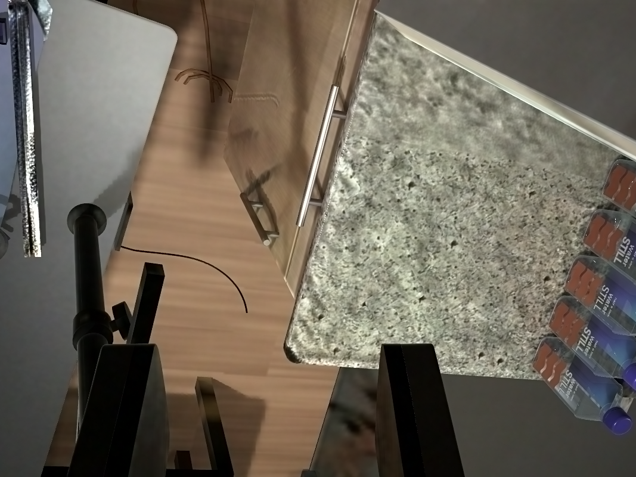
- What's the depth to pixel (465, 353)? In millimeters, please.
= 1184
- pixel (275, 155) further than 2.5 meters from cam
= no
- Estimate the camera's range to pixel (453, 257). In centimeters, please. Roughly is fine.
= 110
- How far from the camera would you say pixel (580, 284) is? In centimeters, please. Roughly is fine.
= 113
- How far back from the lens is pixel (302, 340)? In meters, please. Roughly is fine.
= 1.09
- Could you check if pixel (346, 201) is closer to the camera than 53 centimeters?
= no
